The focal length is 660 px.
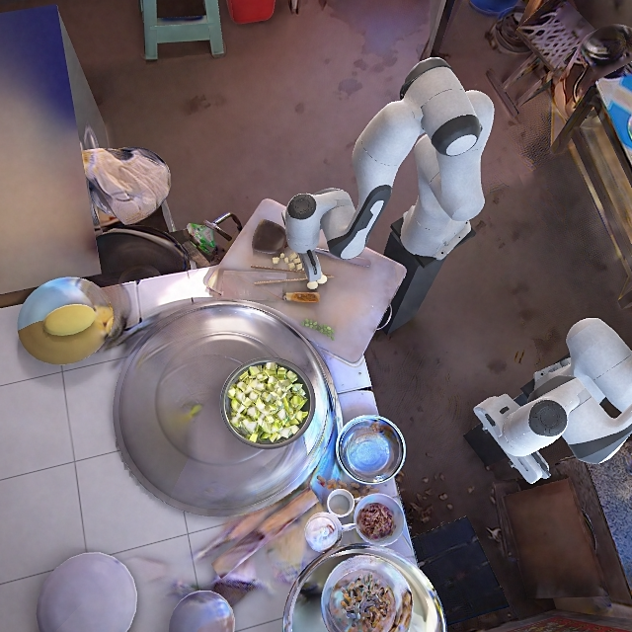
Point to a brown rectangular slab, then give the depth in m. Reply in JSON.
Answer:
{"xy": [569, 558], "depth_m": 2.017}

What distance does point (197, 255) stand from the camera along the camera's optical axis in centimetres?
206.7

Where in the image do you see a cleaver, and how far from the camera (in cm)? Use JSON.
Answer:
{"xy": [247, 289], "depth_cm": 192.1}

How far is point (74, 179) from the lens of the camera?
203.5 cm

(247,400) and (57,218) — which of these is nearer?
(247,400)

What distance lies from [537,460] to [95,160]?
1577 millimetres

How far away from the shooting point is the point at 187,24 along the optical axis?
112.34 inches

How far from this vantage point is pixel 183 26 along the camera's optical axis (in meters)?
2.858

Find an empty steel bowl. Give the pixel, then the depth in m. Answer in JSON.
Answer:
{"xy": [362, 446], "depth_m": 1.793}

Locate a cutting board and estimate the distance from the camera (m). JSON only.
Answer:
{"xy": [355, 287], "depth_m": 1.945}

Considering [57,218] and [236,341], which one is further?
[57,218]

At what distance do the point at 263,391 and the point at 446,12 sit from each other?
79.30 inches

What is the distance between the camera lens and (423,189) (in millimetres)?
1762

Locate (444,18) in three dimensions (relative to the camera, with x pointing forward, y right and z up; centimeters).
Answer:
(285.5, 56.1, 129.5)

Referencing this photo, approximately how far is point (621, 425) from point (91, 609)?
125.4 cm

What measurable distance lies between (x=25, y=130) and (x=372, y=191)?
1.258m

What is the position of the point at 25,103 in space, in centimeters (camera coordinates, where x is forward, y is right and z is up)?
(212.5, -94.2, 68.9)

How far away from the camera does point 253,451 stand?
1697 mm

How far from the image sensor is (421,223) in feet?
6.101

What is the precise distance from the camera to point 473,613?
1.957 metres

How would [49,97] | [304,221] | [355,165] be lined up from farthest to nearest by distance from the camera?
1. [49,97]
2. [304,221]
3. [355,165]
